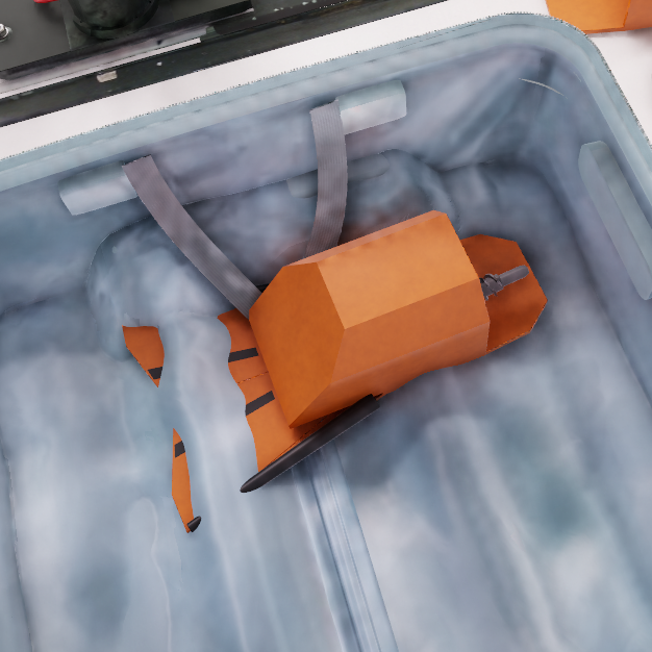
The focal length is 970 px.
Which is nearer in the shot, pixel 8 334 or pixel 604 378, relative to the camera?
pixel 604 378

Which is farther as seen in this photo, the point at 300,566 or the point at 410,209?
the point at 410,209

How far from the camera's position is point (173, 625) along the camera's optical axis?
0.543m

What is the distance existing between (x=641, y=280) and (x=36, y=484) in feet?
1.196

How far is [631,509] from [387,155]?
0.257 metres

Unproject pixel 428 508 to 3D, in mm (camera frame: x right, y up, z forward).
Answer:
(57, -102, 541)

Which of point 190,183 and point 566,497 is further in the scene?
point 190,183

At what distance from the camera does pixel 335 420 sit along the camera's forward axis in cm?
55.8

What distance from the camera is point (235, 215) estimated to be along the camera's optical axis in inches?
23.65

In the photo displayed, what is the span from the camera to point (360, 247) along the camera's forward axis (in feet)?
1.755

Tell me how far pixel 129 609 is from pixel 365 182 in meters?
0.288

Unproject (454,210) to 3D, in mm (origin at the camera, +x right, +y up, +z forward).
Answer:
(82, 74, 620)

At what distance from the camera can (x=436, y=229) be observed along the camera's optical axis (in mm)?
535

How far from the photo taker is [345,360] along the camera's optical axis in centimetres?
52.3

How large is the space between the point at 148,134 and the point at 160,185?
0.034 meters

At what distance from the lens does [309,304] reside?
1.771ft

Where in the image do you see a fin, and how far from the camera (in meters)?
(416, 309), 0.520 meters

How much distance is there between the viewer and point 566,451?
1.821 feet
